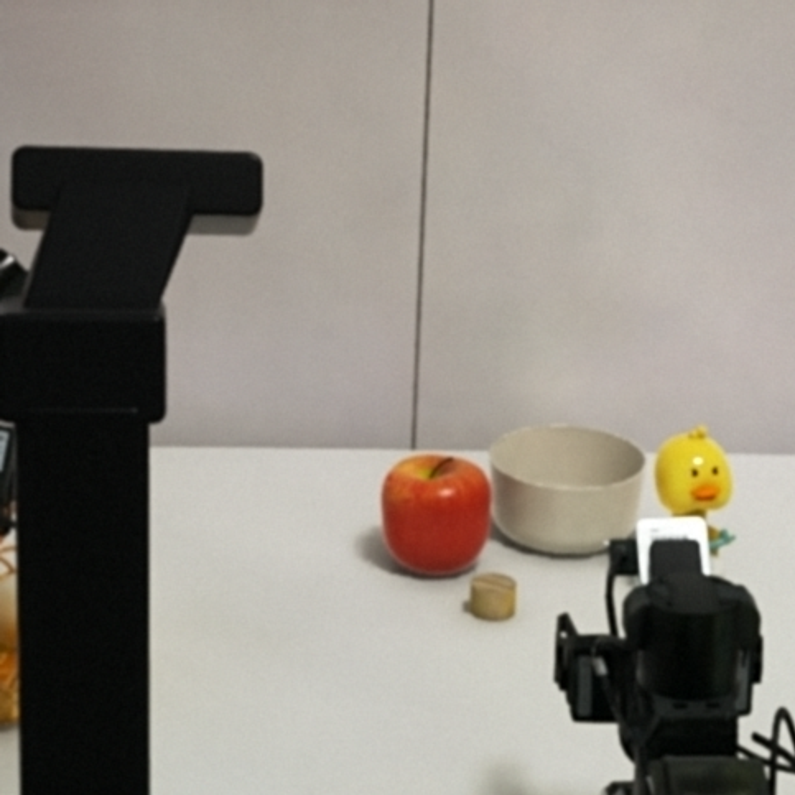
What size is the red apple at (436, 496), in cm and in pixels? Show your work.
Physical size ≈ 8.5 cm
Opposite edges: (436, 454), (436, 574)
Size in pixels = 574 - 454 = 120 px
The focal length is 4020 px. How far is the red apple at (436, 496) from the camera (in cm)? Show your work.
Distance from the camera = focal length * physical size / size in pixels = 4020 * 8.5 / 120 = 284.8 cm
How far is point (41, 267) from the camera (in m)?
2.135
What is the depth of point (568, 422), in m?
2.946
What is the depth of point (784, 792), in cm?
249.9
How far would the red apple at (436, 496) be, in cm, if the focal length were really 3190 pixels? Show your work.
Distance from the camera = focal length * physical size / size in pixels = 3190 * 8.5 / 120 = 226.0 cm
